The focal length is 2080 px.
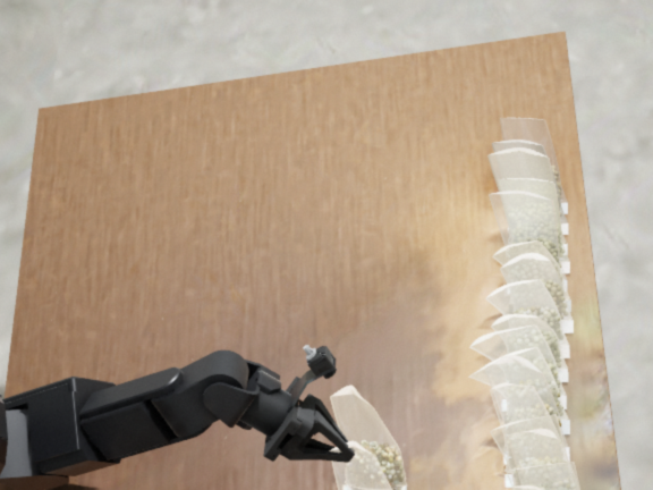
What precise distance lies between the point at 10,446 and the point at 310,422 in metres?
0.395

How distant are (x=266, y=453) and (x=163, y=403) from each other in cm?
13.5

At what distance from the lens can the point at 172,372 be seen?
2.459 m

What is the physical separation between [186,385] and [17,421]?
26.4 centimetres

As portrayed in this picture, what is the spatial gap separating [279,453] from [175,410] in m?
0.133

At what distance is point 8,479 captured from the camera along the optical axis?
2.560m

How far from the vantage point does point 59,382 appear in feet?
8.352

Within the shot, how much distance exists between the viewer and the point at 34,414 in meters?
2.558

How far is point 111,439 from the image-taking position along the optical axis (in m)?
2.510

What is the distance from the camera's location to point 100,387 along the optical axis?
8.427ft

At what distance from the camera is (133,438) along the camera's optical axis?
2.496m

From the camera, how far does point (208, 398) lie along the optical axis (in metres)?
2.427

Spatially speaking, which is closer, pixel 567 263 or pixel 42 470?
pixel 42 470

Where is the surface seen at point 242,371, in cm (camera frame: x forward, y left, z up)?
(245.0, 9.9, -14.9)

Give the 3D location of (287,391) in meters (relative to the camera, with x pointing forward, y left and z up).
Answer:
(2.509, 0.047, -0.177)

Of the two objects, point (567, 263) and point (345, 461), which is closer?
point (345, 461)

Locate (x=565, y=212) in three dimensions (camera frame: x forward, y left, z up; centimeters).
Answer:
(285.3, -32.7, 4.4)

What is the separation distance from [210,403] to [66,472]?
249 millimetres

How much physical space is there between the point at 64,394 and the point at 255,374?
9.62 inches

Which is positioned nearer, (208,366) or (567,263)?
(208,366)

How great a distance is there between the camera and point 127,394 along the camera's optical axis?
248.1 cm
